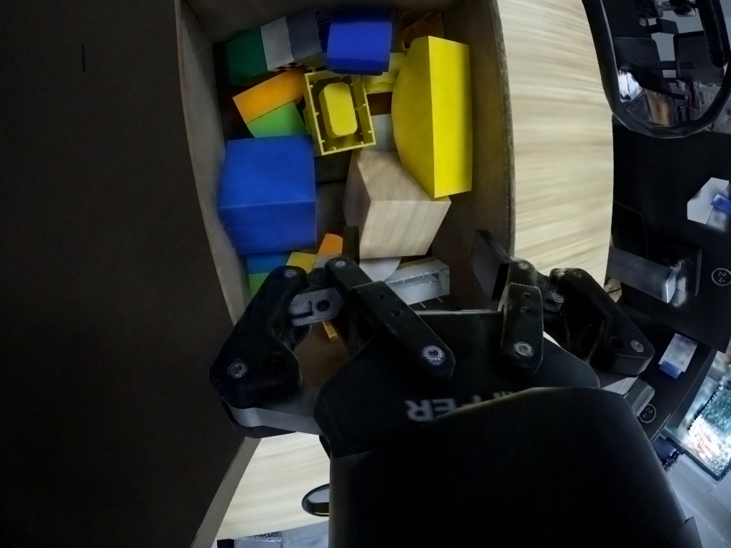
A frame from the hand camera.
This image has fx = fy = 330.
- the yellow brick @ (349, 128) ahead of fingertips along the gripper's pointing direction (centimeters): 3.0
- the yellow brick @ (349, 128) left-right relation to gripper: left
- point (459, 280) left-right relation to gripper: right
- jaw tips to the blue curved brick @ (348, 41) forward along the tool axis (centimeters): 2.1
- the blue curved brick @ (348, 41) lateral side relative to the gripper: left
